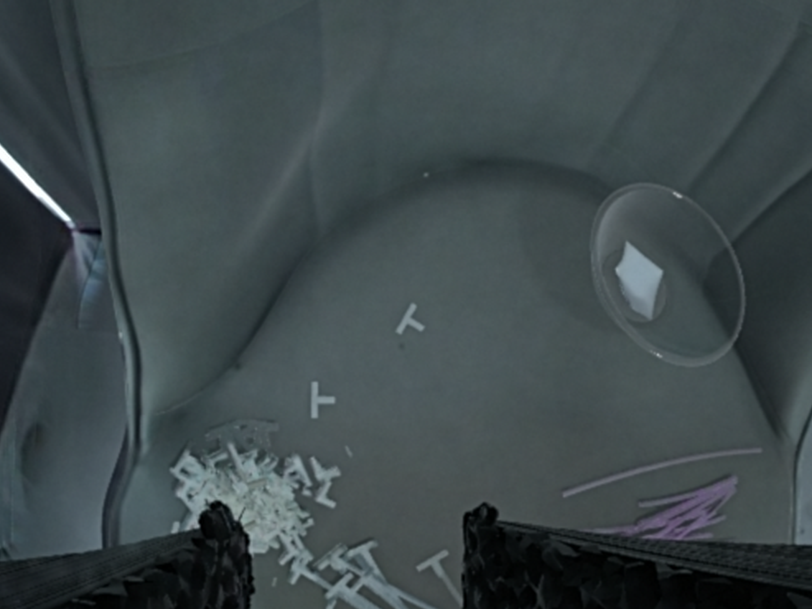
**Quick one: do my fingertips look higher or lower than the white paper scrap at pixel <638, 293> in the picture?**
Lower.

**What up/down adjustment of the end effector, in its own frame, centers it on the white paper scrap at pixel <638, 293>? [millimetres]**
19 mm up.

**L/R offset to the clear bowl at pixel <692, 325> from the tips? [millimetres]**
223 mm right.

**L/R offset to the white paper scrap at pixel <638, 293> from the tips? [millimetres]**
192 mm right.

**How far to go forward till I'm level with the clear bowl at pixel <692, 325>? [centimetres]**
24.2 cm.

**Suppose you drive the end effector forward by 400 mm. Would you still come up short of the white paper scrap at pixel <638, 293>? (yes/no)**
No.

